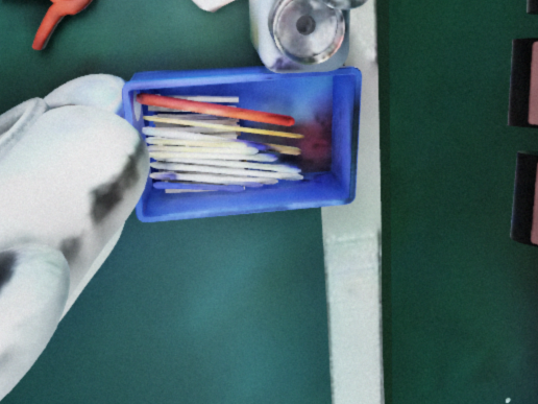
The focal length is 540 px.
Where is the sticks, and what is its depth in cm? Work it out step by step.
Pixel: (224, 165)
Opposite edges: (221, 190), (225, 141)
Apparent span = √((225 − 221)² + (190 − 141)²) = 49 px
Actual span ≈ 3.4 cm
Depth = focal length × actual span / apparent span = 540 × 3.4 / 49 = 37.5 cm
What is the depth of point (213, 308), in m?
0.414
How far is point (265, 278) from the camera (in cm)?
41.3
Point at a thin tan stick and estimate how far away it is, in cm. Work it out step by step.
Pixel: (213, 125)
Opposite edges: (142, 117), (304, 136)
Apparent span = √((304 − 142)² + (136 − 117)²) = 163 px
Actual span ≈ 10.5 cm
Depth = focal length × actual span / apparent span = 540 × 10.5 / 163 = 34.8 cm
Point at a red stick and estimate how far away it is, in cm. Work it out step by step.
Pixel: (283, 118)
Opposite edges: (136, 97), (294, 121)
Apparent span = √((294 − 136)² + (121 − 97)²) = 160 px
Actual span ≈ 10.1 cm
Depth = focal length × actual span / apparent span = 540 × 10.1 / 160 = 34.1 cm
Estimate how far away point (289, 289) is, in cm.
42.0
